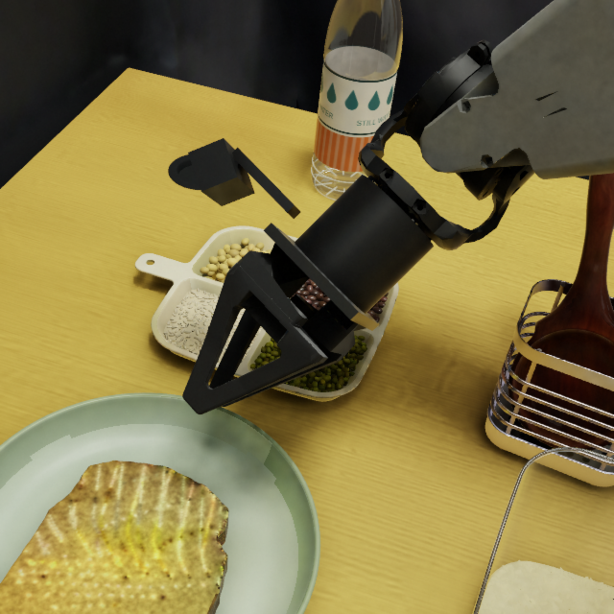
> How far does the camera sit from the clear box at x=577, y=537? Roughly is fine.
49 centimetres
> How far from the camera would you say the silver wire basket at x=523, y=444 is? Roughly is fine.
58 centimetres
> How far into the scene is point x=432, y=398, counting from the camera? Roughly is fine.
63 centimetres
> Point x=336, y=425 vs point x=513, y=583: is the first one nearer the camera? Yes or no?
no
